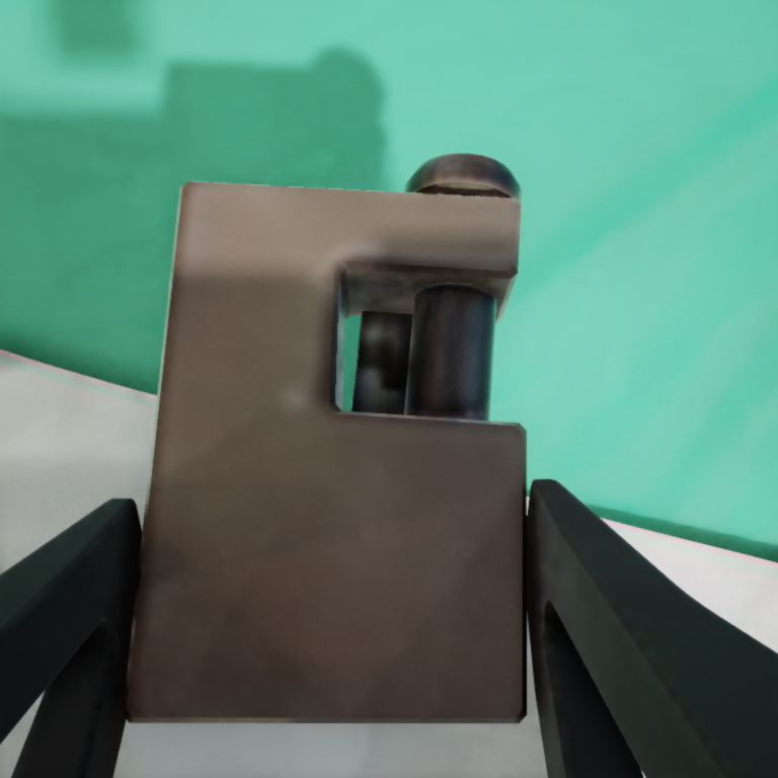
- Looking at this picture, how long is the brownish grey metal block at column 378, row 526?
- Around 6.7 centimeters long.
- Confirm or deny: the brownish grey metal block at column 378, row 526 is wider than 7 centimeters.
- no
